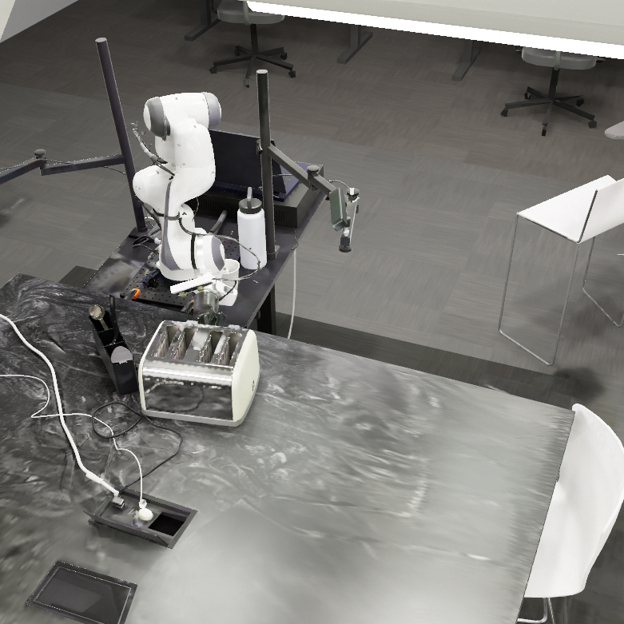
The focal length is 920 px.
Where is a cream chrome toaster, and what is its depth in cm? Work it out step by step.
Pixel: (176, 387)
Endpoints: (139, 364), (258, 379)
Apparent span = √((258 - 139)² + (379 - 364)²) = 120 px
True span ≈ 33.1 cm
Depth = focal length × true span / apparent span = 920 × 33.1 / 120 = 253.8 cm
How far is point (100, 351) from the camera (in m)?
2.661
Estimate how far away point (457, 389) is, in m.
2.589
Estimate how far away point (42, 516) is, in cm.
221.2
